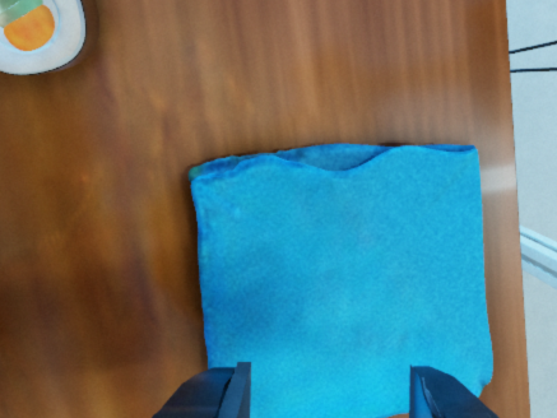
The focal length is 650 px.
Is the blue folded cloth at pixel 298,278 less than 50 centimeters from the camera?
Yes

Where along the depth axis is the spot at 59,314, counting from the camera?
That's 23.2 centimeters.

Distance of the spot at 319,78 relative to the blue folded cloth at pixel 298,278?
Best guess: 7.2 centimeters.

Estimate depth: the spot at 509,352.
Somewhere near 26.0 centimeters.

